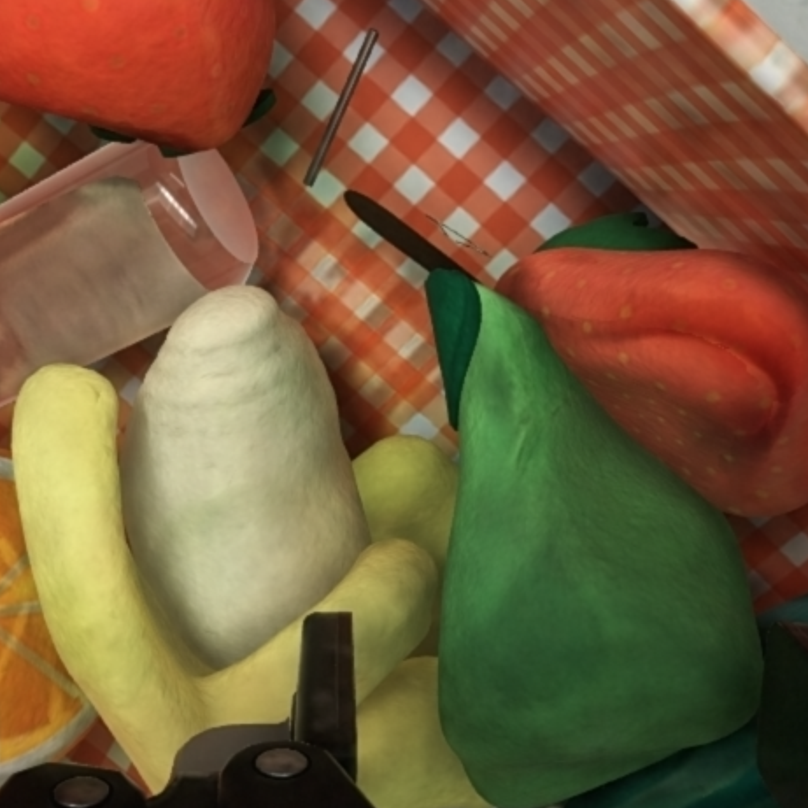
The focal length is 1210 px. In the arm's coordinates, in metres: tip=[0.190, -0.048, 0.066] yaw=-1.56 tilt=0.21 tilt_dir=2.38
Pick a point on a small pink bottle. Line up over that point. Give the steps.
Small pink bottle: pixel (128, 277)
Going straight down, the gripper lands at: (542, 509)
Error right in the picture ≈ -0.068 m
Error up in the picture ≈ 0.043 m
Picture right, in the arm's axes = (cos(yaw), sin(yaw)) = (cos(-1.56), sin(-1.56)) = (0.011, -1.000)
Picture up, in the arm's axes = (-sin(yaw), cos(yaw)) = (1.000, 0.011)
Move = error right × picture right + error up × picture up = -0.068 × (0.011, -1.000) + 0.043 × (1.000, 0.011) = (0.042, 0.068) m
Goal = tip + move = (0.190, -0.048) + (0.042, 0.068) = (0.232, 0.020) m
Distance to move = √(0.042² + 0.068²) = 0.080 m
Lined up to begin with (within 0.02 m)? 0.080 ≥ 0.02, so no
